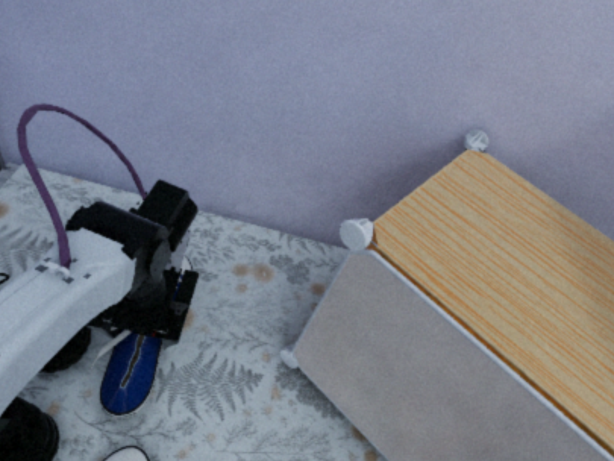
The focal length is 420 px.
depth of the point at (143, 435)
a. 21.9 in
b. 2.7 in
c. 10.9 in
d. 5.5 in

a

depth of the blue shoe seen at (123, 390)
a. 11.0 in
b. 35.7 in
c. 19.8 in

c

depth of the point at (428, 431)
a. 10.1 in
b. 5.1 in
c. 19.9 in

c

depth of the point at (429, 252)
a. 8.3 in
b. 39.4 in
c. 18.1 in
d. 85.9 in

c

depth of the point at (399, 301)
a. 17.2 in
b. 5.0 in
c. 9.3 in
d. 2.7 in

a

depth of the point at (546, 410)
a. 21.4 in
b. 14.7 in

b

What's the distance to the point at (75, 349) from the camera position?
a. 22.2 in
b. 11.3 in
c. 85.3 in
d. 43.5 in

a

